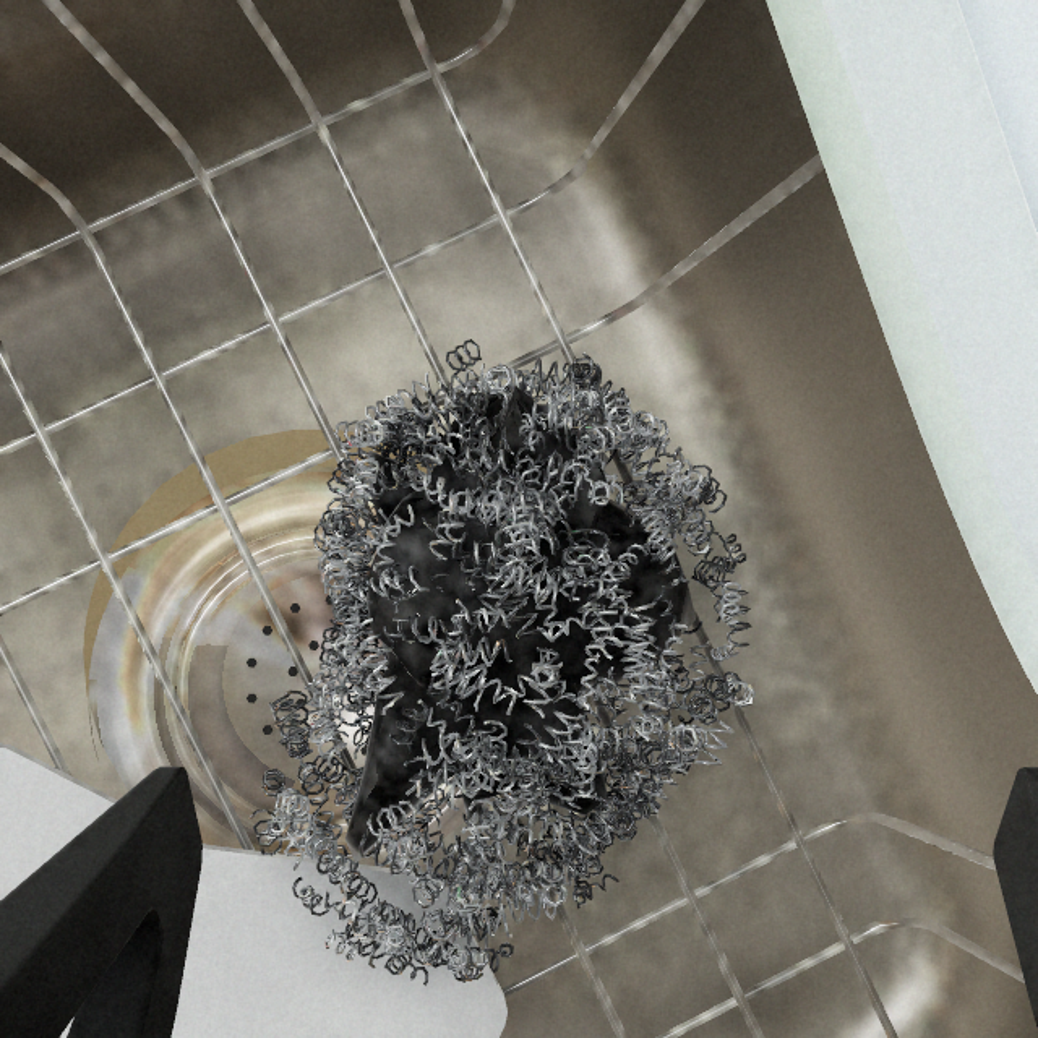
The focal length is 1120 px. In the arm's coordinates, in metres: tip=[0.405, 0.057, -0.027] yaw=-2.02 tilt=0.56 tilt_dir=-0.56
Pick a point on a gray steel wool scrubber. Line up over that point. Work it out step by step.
Gray steel wool scrubber: pixel (513, 654)
Where the gripper would land: (545, 703)
Gap right in the picture ≈ -0.005 m
Gap up in the picture ≈ 0.009 m
Picture right, in the arm's axes = (cos(yaw), sin(yaw)) = (cos(-2.02), sin(-2.02)) = (-0.434, -0.901)
Picture up, in the arm's axes = (-sin(yaw), cos(yaw)) = (0.901, -0.434)
Move = gap right * picture right + gap up * picture up = -0.005 * (-0.434, -0.901) + 0.009 * (0.901, -0.434) = (0.010, 0.001) m
Goal = tip + move = (0.405, 0.057) + (0.010, 0.001) = (0.415, 0.058) m
Length of the move = sqrt(0.010^2 + 0.001^2) = 0.010 m
Lined up already (within 0.02 m)? 0.010 < 0.02, so yes
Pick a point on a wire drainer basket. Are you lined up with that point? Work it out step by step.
Wire drainer basket: pixel (159, 380)
Where the gripper would land: (545, 703)
Gap right in the picture ≈ -0.071 m
Gap up in the picture ≈ 0.058 m
Picture right, in the arm's axes = (cos(yaw), sin(yaw)) = (cos(-2.02), sin(-2.02)) = (-0.434, -0.901)
Picture up, in the arm's axes = (-sin(yaw), cos(yaw)) = (0.901, -0.434)
Move = gap right * picture right + gap up * picture up = -0.071 * (-0.434, -0.901) + 0.058 * (0.901, -0.434) = (0.083, 0.039) m
Goal = tip + move = (0.405, 0.057) + (0.083, 0.039) = (0.488, 0.096) m
Length of the move = sqrt(0.083^2 + 0.039^2) = 0.092 m
Lined up (within 0.02 m)? 0.092 >= 0.02, so no
